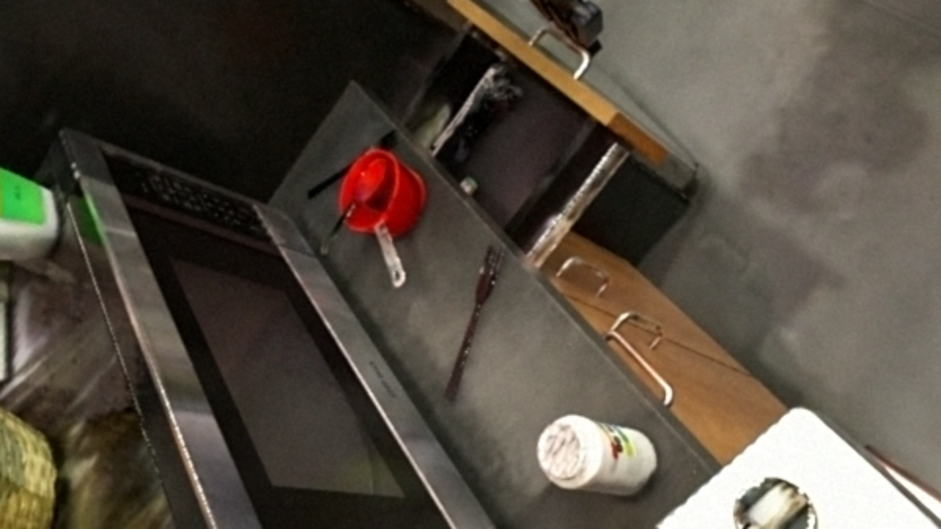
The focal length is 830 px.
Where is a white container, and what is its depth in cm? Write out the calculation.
Pixel: (603, 447)
Opposite edges: (588, 490), (605, 423)
Apparent span = sqrt((605 - 588)^2 + (490 - 423)^2) = 69 px
Real span ≈ 5.2 cm
Distance = focal length * real span / apparent span = 830 * 5.2 / 69 = 62.6 cm
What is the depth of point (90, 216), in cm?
73.6
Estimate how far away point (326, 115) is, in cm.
109.1
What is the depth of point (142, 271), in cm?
69.7
